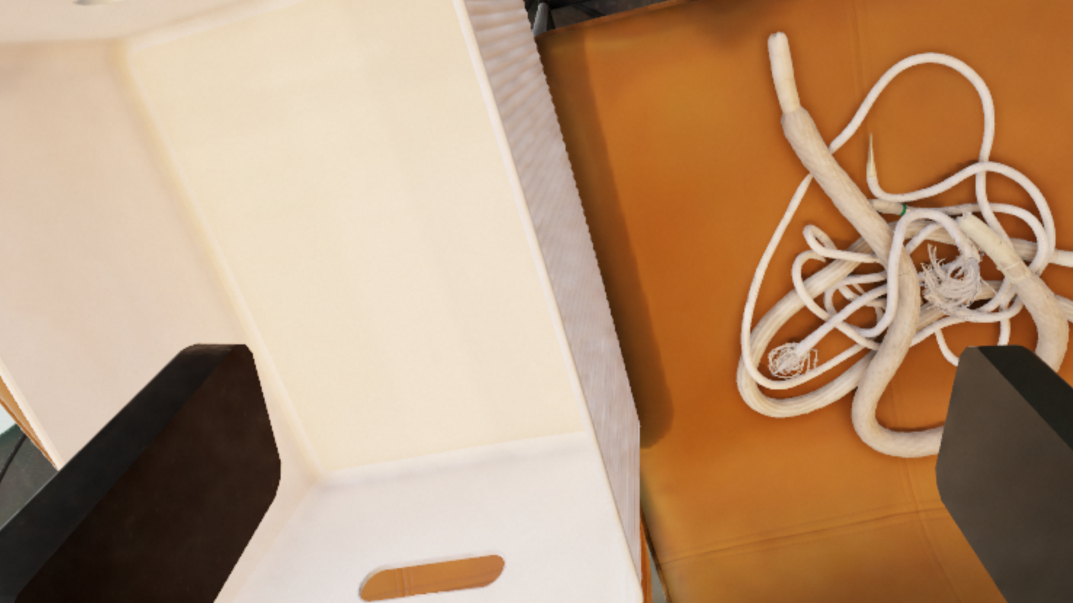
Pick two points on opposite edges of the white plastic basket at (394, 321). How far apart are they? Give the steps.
Physical span ~ 31.2 cm
Opposite edges: (8, 389), (585, 223)
Span in the image = sqrt((585 - 8)**2 + (389 - 223)**2) = 600 px
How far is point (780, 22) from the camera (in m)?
0.455
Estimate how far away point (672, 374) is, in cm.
51.7
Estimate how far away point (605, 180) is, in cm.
45.7
